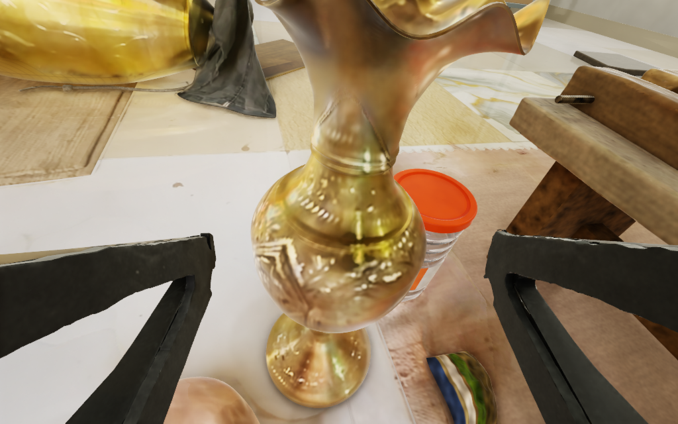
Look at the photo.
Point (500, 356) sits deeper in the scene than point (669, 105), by 3.5 in.
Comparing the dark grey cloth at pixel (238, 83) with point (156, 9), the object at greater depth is the dark grey cloth at pixel (238, 83).
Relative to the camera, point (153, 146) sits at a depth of 22.7 in.
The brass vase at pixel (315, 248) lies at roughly 6.0 in from the camera.
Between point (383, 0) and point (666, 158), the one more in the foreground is point (383, 0).
